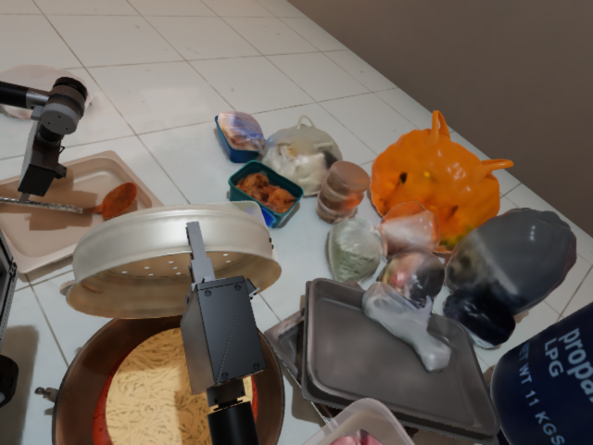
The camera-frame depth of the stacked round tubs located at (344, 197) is 104 centimeters.
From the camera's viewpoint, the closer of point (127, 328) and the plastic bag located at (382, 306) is point (127, 328).
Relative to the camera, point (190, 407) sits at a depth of 64 centimeters.
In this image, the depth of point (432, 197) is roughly 105 centimeters.
